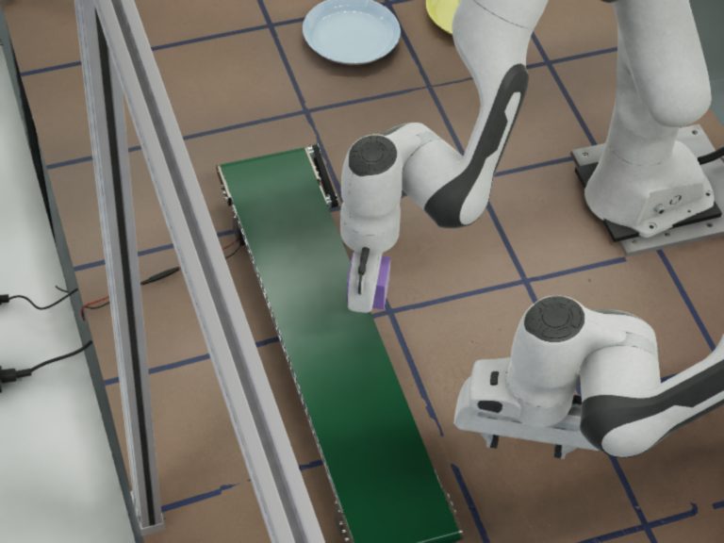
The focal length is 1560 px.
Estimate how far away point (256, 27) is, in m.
2.962
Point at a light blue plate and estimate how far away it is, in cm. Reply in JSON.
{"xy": [350, 21], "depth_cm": 297.8}
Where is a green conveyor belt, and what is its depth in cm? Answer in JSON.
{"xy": [364, 479], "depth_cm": 227.1}
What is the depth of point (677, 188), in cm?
262.9
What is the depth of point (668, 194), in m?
2.632
